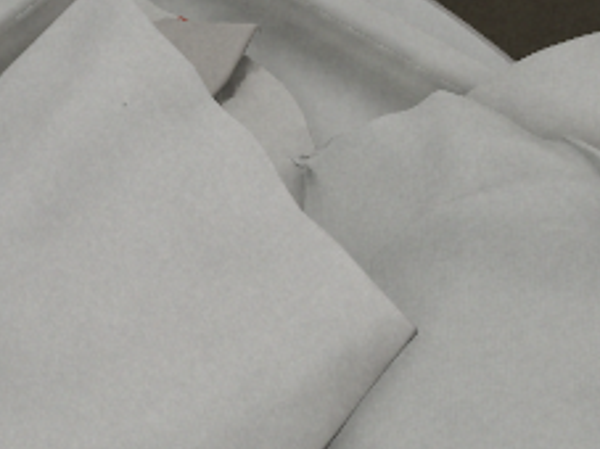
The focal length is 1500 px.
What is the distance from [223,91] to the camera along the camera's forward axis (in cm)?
52.3

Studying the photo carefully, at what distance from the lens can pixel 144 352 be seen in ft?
1.369

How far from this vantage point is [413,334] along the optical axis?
15.93 inches

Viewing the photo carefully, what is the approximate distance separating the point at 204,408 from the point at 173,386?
0.012 meters

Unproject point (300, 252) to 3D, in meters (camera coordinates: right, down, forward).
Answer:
(0.000, 0.008, 0.419)

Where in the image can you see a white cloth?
[72, 415]

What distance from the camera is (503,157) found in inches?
16.97

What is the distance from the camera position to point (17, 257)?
43.7cm

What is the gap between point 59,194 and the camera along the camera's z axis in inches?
17.46

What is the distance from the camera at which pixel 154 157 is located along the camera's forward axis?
1.465 feet

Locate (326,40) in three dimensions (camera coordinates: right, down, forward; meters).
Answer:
(0.009, -0.063, 0.525)

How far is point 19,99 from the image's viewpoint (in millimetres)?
478
